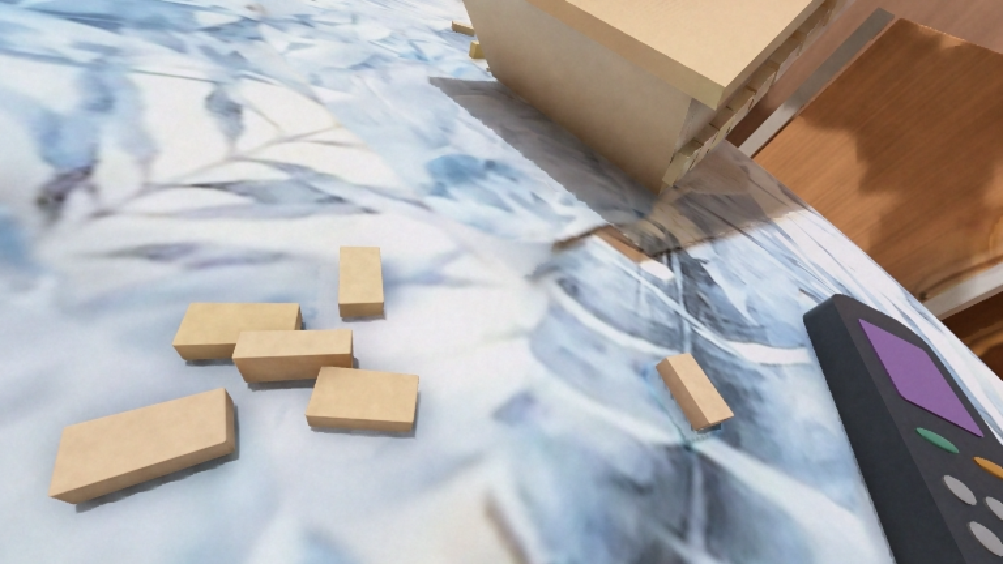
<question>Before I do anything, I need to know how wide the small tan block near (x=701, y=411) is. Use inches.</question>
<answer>0.5 in.</answer>
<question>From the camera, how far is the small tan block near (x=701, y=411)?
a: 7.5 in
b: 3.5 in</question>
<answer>b</answer>
